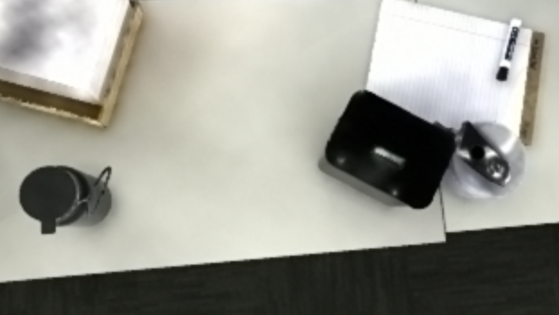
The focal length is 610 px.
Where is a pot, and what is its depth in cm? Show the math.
Pixel: (482, 171)
Edge pixels: (474, 121), (501, 197)
Span in pixels = sqrt((501 - 474)**2 + (197 - 121)**2) = 81 px
Real span ~ 12.9 cm
Distance = focal length * real span / span in pixels = 610 * 12.9 / 81 = 97.1 cm
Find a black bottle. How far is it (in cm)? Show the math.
Pixel: (60, 207)
Edge pixels: (65, 165), (65, 226)
Span in pixels = 226 - 165 = 61 px
Real span ~ 8.2 cm
Distance = focal length * real span / span in pixels = 610 * 8.2 / 61 = 82.0 cm
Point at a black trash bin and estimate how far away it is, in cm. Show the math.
Pixel: (398, 164)
Edge pixels: (334, 126), (442, 180)
Span in pixels = sqrt((442 - 334)**2 + (180 - 126)**2) = 121 px
Real span ~ 17.7 cm
Distance = focal length * real span / span in pixels = 610 * 17.7 / 121 = 89.2 cm
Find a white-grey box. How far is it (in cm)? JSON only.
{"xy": [54, 33], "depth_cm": 93.0}
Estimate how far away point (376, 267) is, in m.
2.073
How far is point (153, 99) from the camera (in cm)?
105.0
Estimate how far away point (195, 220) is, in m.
1.019
